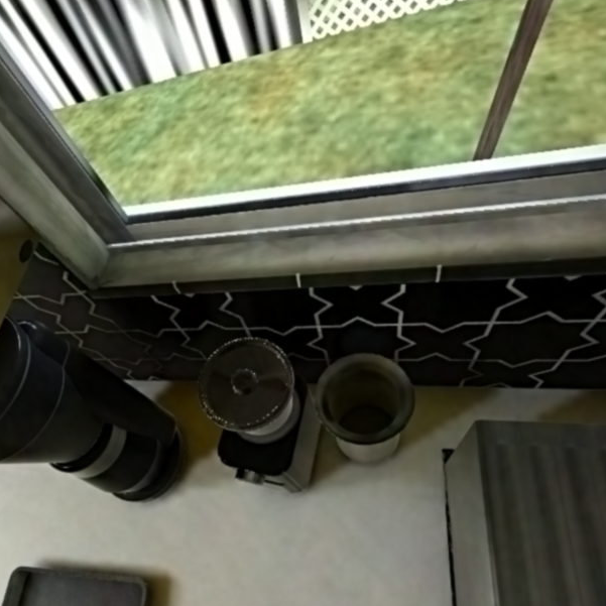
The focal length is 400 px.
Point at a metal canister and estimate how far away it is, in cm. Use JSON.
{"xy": [368, 430], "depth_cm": 68.8}
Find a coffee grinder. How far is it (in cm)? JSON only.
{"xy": [265, 430], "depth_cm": 51.4}
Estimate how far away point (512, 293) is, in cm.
44.2
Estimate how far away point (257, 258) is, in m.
0.49
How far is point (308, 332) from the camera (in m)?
0.58
